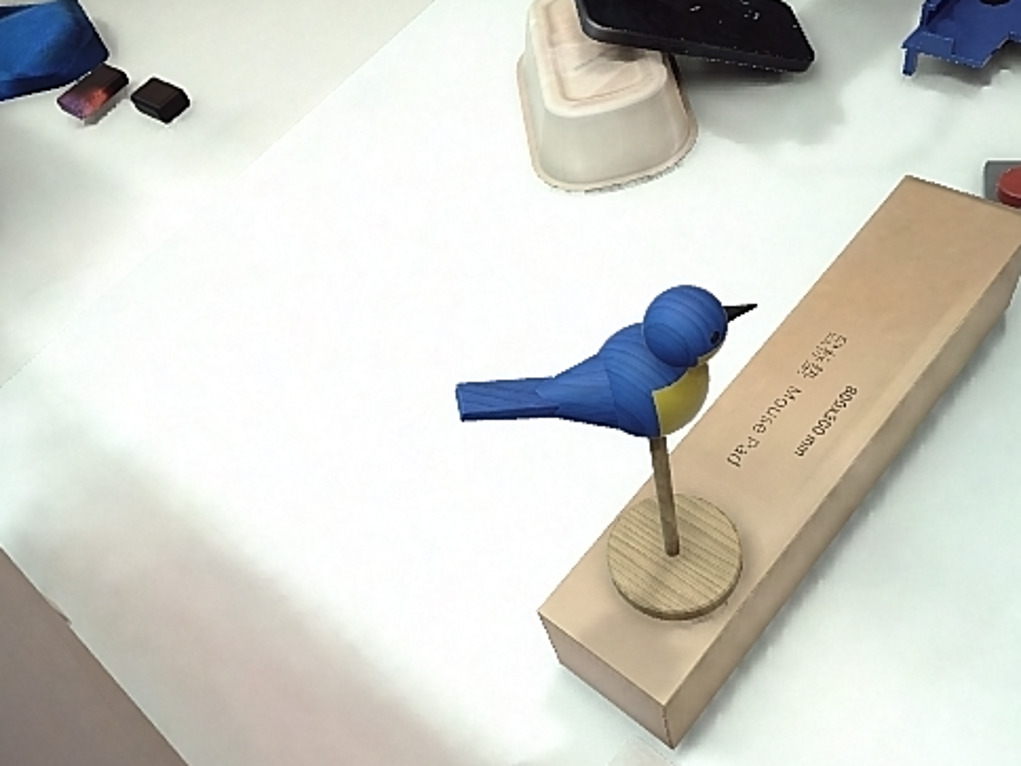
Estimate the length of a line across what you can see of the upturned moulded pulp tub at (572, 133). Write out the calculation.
True span ≈ 11.4 cm
Opposite edges: (521, 101), (677, 62)
Span in the image = √((677 - 521)² + (101 - 62)²) = 161 px
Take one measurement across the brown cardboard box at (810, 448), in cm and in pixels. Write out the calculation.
True span ≈ 8.5 cm
Opposite edges: (727, 385), (868, 492)
Span in the image = √((868 - 727)² + (492 - 385)²) = 177 px
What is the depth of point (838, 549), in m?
0.43
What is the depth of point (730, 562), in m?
0.36
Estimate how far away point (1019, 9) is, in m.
0.56
